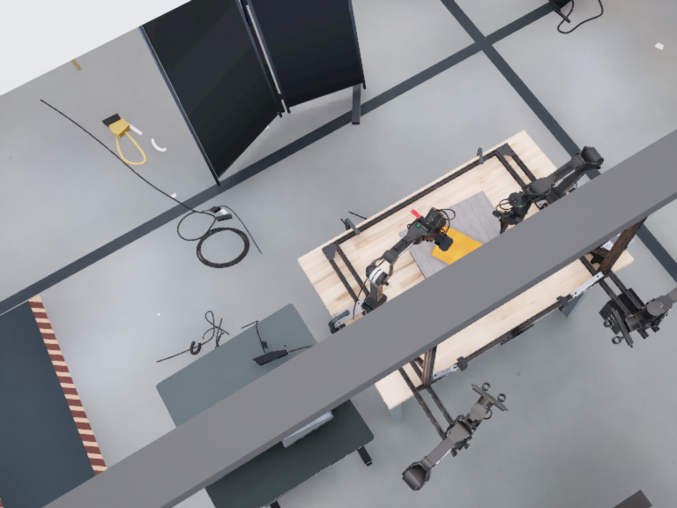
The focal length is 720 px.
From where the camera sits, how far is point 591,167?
2.841 m

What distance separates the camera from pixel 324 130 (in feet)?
14.487

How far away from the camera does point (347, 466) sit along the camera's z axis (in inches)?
143.48

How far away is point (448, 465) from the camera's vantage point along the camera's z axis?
3607mm

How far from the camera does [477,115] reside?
4.367 m

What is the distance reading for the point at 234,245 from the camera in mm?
4170

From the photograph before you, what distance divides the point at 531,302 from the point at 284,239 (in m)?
1.613

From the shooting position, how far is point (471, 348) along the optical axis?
9.798 feet

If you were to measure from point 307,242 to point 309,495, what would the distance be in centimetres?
138.2

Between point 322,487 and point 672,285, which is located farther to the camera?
point 672,285

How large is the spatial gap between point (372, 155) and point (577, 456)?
79.31 inches

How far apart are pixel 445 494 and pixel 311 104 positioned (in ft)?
7.936

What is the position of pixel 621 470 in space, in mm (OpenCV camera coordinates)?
(1387, 1059, 3530)

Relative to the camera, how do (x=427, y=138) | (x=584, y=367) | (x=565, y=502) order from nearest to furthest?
(x=565, y=502), (x=584, y=367), (x=427, y=138)

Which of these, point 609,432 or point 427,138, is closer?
point 609,432

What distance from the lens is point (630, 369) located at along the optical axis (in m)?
3.714

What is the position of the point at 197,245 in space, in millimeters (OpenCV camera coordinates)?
(-814, -49, 4178)

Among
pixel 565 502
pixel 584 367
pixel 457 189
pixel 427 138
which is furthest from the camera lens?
pixel 427 138

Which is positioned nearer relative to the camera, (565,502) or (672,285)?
(565,502)

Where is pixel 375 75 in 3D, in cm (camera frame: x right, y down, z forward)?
(23.0, -112.4, 454.2)

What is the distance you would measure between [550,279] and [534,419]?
37.02 inches

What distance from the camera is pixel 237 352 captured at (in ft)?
9.565

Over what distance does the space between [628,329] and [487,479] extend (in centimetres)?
123.0
